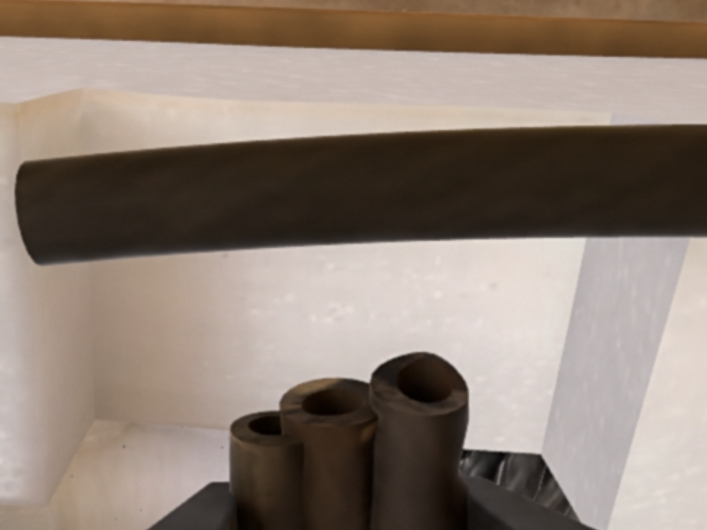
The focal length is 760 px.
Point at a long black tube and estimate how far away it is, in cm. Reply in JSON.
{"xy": [675, 170], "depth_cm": 7.4}
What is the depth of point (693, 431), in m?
0.097
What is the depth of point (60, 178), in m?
0.078
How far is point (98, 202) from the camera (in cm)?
7.8
